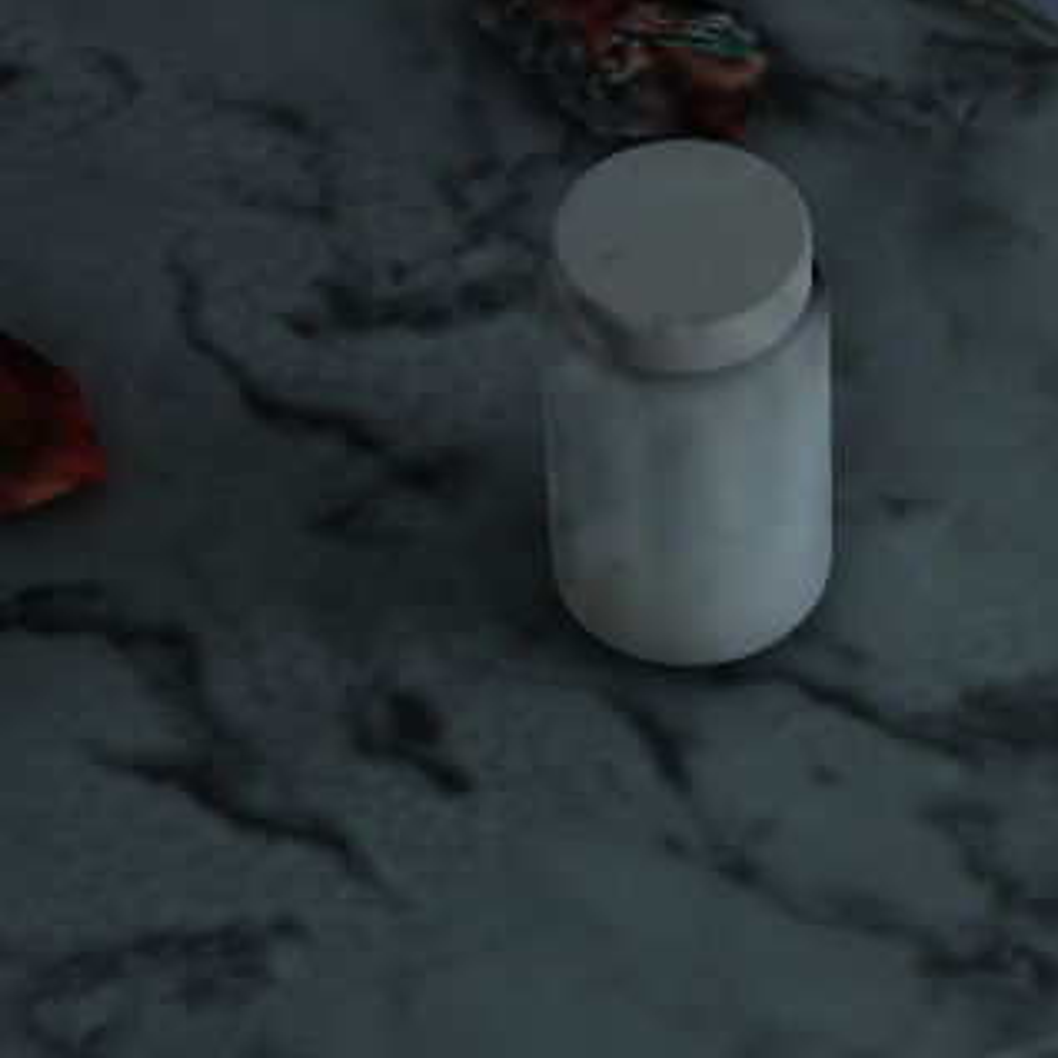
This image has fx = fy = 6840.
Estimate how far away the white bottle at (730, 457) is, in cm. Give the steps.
Actual span ≈ 5.3 cm
Endpoints: (545, 462), (831, 455)
Span in the image = √((831 - 545)² + (462 - 455)²) = 286 px
Depth = focal length · actual span / span in the image = 6840 · 5.3 / 286 = 126.8 cm
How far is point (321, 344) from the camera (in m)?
1.335
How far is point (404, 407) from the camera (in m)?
1.325
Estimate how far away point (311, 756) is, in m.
1.267
